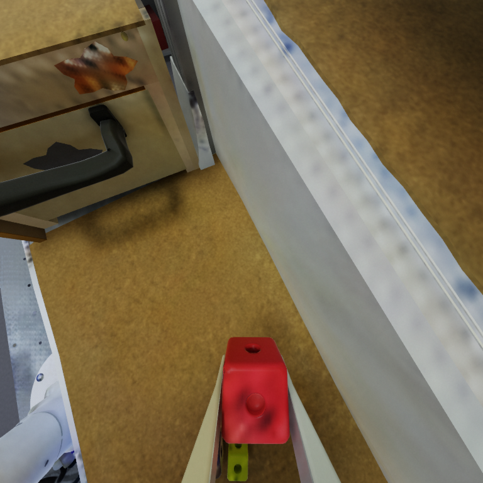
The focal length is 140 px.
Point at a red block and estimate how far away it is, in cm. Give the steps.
Pixel: (244, 394)
Opposite edges: (222, 390), (287, 390)
Size in pixels = 287 − 222 = 65 px
Real size ≈ 3.3 cm
Distance from the camera = focal length × real size / size in pixels = 140 × 3.3 / 65 = 7.1 cm
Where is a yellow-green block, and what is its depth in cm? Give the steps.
Pixel: (237, 458)
Opposite edges: (227, 461), (247, 462)
Size in pixels = √((247 − 227)² + (462 − 461)²) = 20 px
Real size ≈ 3.3 cm
Distance from the camera = focal length × real size / size in pixels = 140 × 3.3 / 20 = 23.1 cm
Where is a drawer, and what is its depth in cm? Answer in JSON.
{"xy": [65, 140], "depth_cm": 21.3}
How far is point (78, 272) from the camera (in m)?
0.321
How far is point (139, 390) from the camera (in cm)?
27.9
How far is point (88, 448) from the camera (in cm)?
26.1
